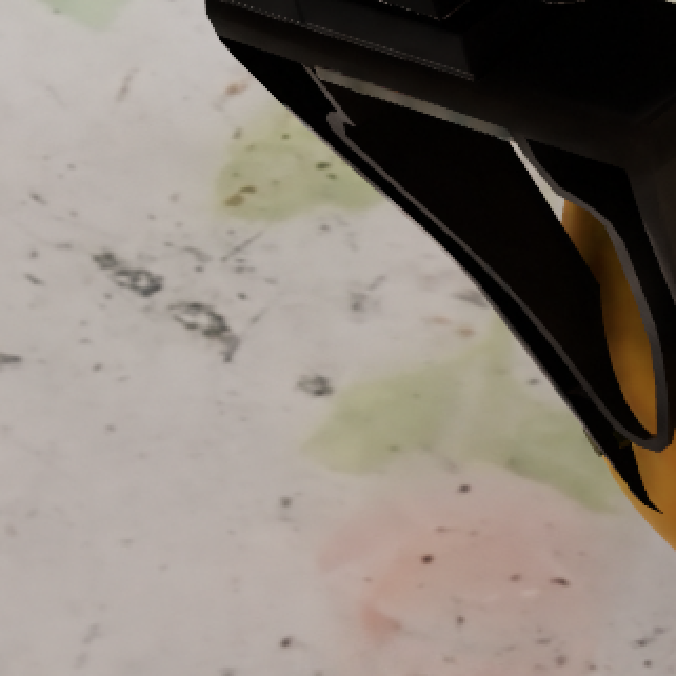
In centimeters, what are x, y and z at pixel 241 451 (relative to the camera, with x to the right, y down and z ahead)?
(-1.5, 1.8, 63.6)

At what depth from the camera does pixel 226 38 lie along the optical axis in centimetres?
42.2

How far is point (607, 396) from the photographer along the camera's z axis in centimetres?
43.9

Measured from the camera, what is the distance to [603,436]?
1.464 ft

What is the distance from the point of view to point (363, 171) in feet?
1.412

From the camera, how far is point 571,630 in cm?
61.1

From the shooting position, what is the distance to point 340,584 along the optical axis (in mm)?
619

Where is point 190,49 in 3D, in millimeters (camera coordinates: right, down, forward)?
(-25, -49, 693)

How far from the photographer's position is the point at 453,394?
2.105 feet

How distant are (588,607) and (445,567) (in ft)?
0.075

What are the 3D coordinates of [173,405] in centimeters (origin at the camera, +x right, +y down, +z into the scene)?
(-2.6, 1.1, 64.3)

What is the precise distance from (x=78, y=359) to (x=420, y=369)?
2.14 inches

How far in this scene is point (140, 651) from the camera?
61.3 cm

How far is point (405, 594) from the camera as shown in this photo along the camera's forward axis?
0.617m
